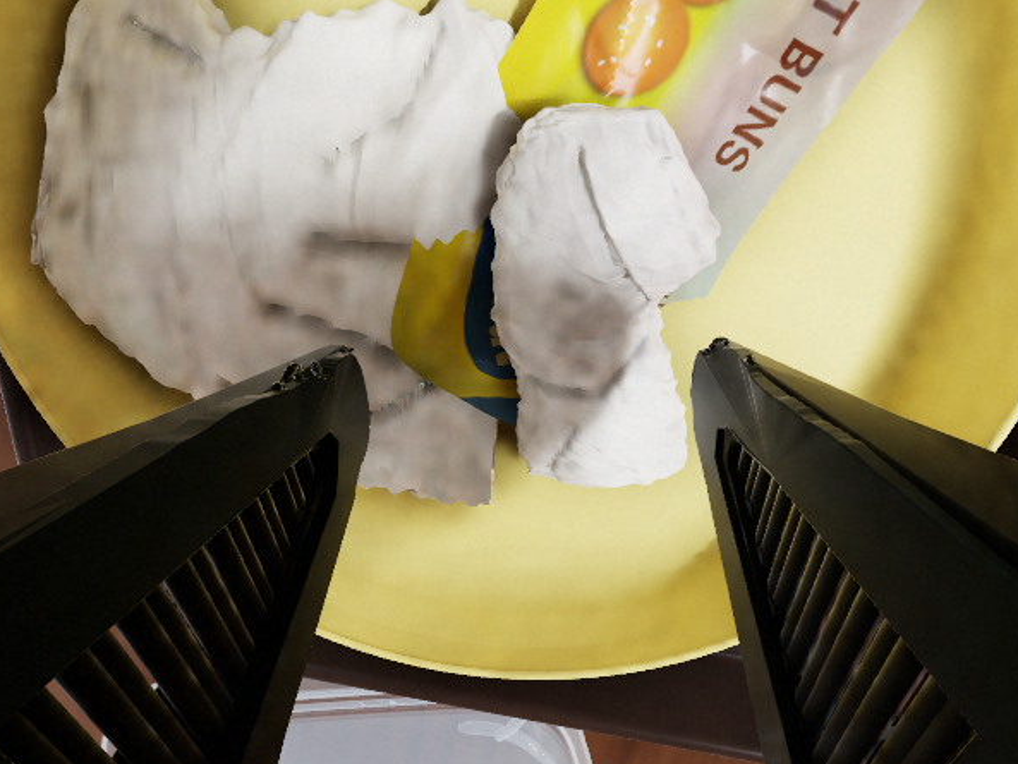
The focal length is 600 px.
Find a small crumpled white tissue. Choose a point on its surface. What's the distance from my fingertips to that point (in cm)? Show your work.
Where the fingertips would meet: at (540, 380), depth ≈ 8.4 cm
Small crumpled white tissue: at (565, 253), depth ≈ 9.5 cm
Ahead = object depth - fingertip depth = 9.5 - 8.4 = 1.1 cm
Right of the fingertips ≈ 0.4 cm
Down from the fingertips ≈ -1.9 cm
Total distance = sqrt(ahead^2 + right^2 + down^2) = sqrt(1.1^2 + 0.4^2 + (-1.9)^2) = 2.2 cm
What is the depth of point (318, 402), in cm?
6.8
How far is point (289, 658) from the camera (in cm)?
6.4
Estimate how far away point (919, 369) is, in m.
0.11
